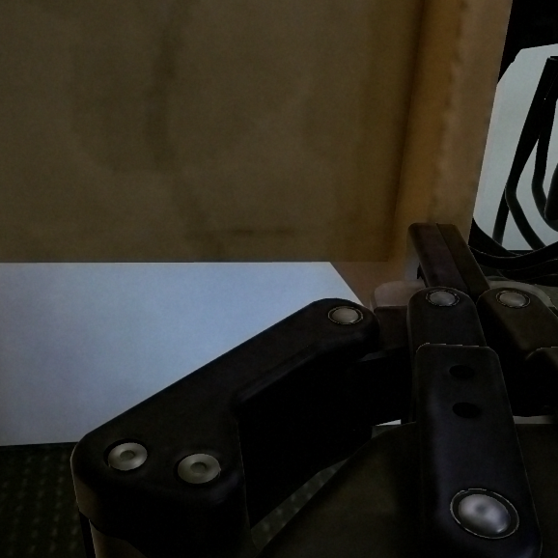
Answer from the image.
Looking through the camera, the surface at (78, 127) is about 0.174 metres away.
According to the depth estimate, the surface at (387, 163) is 0.195 metres from the camera.
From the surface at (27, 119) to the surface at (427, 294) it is 0.108 metres.
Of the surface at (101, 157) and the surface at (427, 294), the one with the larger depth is the surface at (101, 157).
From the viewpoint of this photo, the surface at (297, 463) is 0.120 metres away.
